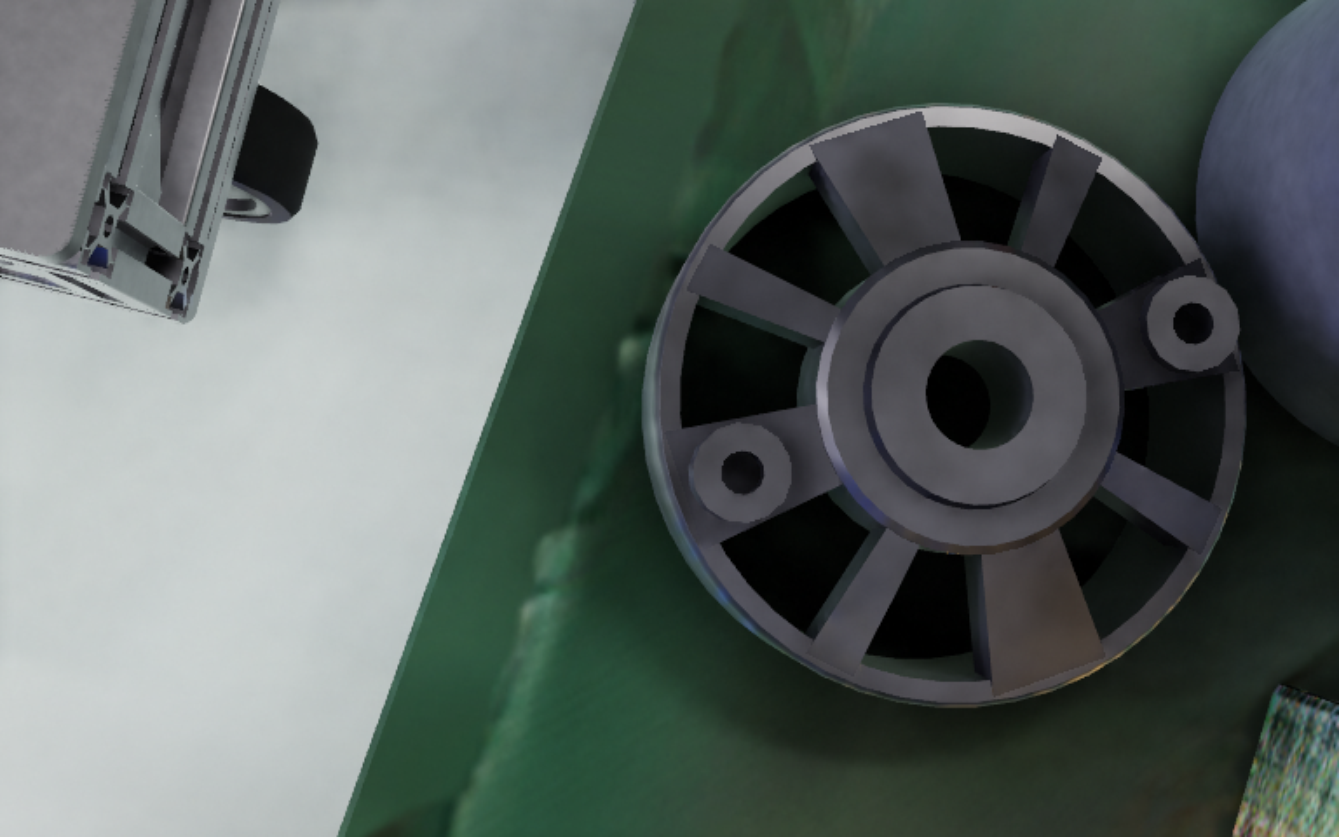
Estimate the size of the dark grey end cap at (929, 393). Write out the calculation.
Real span ≈ 7.3 cm
Opposite edges: (692, 251), (1206, 559)
Span in pixels = sqrt((1206 - 692)^2 + (559 - 251)^2) = 599 px
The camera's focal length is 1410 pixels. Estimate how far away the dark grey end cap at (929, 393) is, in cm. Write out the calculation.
Distance from the camera = focal length * real span / span in pixels = 1410 * 7.3 / 599 = 17.2 cm
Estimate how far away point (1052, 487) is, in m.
0.17
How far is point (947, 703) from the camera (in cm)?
16.9
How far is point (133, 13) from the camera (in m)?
0.37
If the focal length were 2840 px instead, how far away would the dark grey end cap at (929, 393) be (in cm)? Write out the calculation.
Distance from the camera = focal length * real span / span in pixels = 2840 * 7.3 / 599 = 34.6 cm
